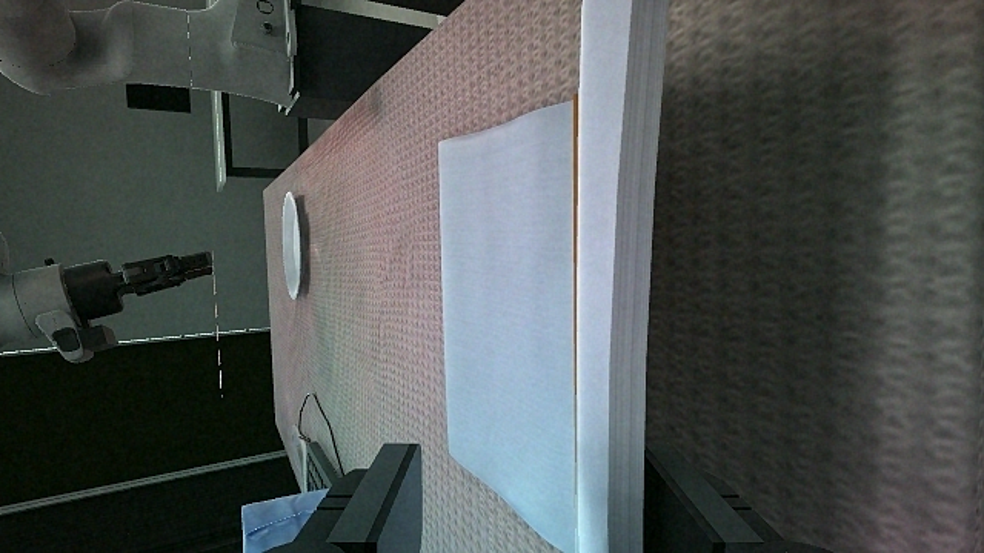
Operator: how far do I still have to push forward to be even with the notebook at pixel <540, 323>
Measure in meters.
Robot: about 0.156 meters
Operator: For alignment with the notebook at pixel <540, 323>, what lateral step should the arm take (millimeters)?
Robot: 17 millimeters right
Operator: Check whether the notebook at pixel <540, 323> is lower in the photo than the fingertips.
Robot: no
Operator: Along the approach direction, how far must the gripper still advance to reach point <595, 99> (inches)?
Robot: about 0.4 inches
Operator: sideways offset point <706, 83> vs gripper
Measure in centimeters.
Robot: 6.3 centimeters right
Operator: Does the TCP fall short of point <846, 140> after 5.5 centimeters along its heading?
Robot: no
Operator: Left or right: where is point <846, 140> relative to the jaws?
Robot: right
